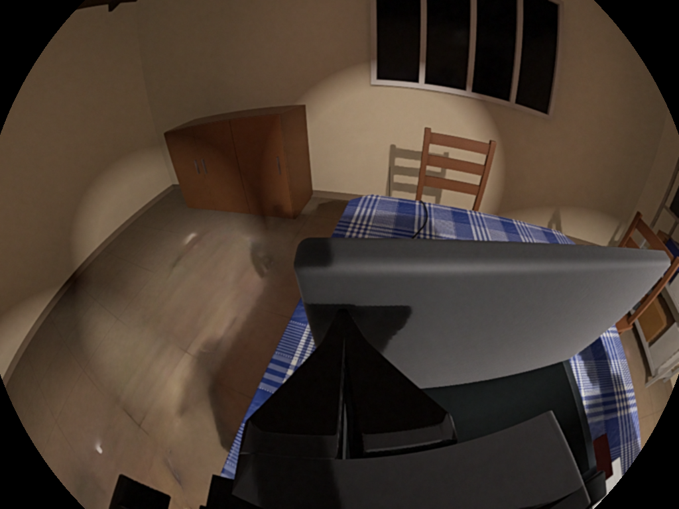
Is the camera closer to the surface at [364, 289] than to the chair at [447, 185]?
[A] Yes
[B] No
A
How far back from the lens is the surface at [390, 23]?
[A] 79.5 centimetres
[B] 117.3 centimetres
B
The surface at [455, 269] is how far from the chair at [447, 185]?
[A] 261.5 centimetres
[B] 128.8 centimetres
B
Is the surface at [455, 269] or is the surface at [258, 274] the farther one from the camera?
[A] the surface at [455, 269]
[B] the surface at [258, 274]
B
